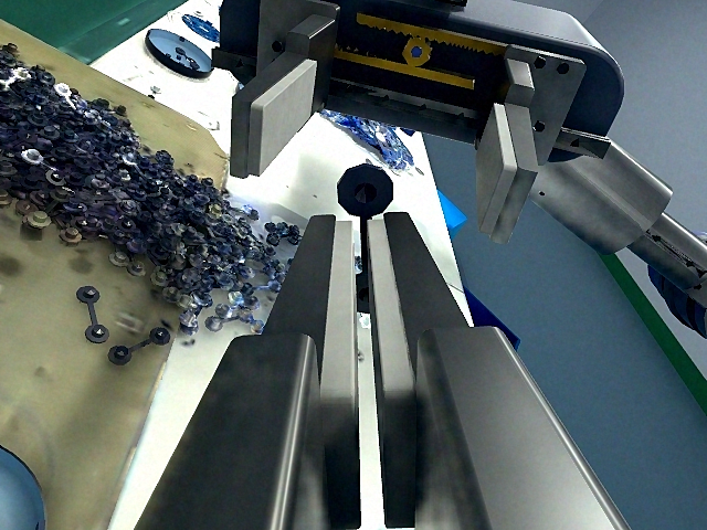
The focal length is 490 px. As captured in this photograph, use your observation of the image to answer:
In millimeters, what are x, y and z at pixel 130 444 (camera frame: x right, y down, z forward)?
(-90, 72, 199)

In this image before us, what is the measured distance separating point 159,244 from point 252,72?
12.8 cm

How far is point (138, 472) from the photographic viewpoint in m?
0.200

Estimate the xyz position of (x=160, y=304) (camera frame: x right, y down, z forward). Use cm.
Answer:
(-10.0, 2.0, 25.6)

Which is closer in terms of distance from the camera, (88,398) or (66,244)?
(88,398)

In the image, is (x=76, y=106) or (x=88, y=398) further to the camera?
(x=76, y=106)

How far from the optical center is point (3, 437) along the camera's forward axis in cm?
17.5

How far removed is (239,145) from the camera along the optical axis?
11.4 cm

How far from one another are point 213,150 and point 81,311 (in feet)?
0.652

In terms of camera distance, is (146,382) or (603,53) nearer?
(603,53)

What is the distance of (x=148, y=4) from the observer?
0.539 m

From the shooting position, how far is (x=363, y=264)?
3.72 inches

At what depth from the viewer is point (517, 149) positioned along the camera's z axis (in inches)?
4.47

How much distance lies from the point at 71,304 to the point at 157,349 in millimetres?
43

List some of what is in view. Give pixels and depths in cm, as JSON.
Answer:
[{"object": "small dark connector", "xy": [115, 353], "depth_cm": 21.8}, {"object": "flat blue disc", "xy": [192, 21], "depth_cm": 56.4}, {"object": "round pale blue cover", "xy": [158, 43], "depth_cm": 47.6}]

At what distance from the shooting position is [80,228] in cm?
25.2

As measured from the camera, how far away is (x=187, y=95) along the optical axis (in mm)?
442

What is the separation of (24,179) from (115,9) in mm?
338
